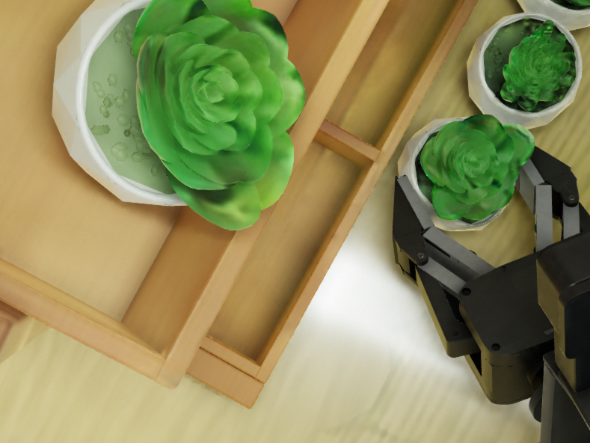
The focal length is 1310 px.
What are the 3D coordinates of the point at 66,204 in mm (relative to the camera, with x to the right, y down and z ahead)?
(-68, -5, 390)

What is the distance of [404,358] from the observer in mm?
750

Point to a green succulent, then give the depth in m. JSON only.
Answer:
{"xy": [505, 60], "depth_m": 0.716}

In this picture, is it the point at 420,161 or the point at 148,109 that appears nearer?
the point at 148,109

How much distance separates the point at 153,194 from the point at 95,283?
54 millimetres

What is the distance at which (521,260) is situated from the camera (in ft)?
2.16

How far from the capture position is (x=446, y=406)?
75.1cm

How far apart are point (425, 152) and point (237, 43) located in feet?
1.15

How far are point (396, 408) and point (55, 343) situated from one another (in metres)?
0.20

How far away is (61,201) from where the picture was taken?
1.277ft

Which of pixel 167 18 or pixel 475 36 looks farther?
pixel 475 36

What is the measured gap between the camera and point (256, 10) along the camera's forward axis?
0.34 metres

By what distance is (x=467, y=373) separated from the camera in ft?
2.47

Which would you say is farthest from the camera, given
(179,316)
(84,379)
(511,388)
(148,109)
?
(84,379)

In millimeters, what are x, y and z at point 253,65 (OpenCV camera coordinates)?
(-11, -41, 345)

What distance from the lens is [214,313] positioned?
0.36m

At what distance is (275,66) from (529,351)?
1.062ft

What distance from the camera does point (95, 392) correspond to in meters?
0.73
